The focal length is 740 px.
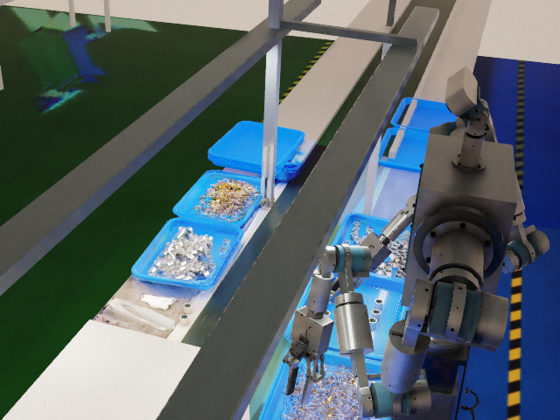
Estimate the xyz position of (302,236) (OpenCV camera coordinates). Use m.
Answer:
(0.039, 0.047, 1.313)

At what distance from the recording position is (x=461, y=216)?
1368 millimetres

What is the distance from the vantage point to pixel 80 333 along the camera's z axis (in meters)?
1.498

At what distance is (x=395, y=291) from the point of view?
2.281 meters

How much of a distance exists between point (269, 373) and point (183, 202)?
0.901m

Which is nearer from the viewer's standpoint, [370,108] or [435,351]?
[435,351]

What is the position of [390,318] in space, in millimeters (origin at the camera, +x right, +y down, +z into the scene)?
(323, 315, 2167)

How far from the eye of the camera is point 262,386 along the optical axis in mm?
1929

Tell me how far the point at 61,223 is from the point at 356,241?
1369mm

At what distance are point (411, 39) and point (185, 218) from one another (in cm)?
96.1

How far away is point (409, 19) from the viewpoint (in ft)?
8.498

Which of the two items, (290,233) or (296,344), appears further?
(296,344)

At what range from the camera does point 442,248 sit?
133.3cm

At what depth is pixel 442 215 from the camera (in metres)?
1.377

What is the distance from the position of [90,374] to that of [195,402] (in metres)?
0.515

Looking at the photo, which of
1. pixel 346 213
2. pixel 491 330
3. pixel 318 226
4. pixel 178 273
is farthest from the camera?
pixel 346 213

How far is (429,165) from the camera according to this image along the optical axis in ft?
4.889
